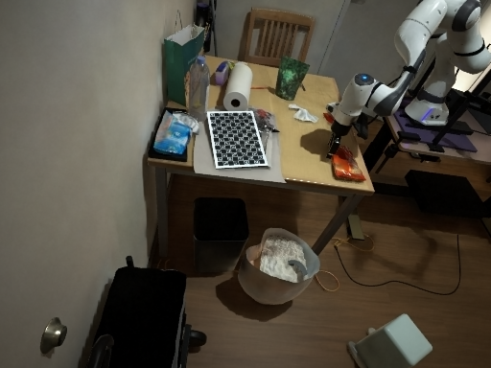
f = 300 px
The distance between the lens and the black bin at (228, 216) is 1.63 meters.
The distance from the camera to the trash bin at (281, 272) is 1.33 meters.
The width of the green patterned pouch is 0.12 meters.
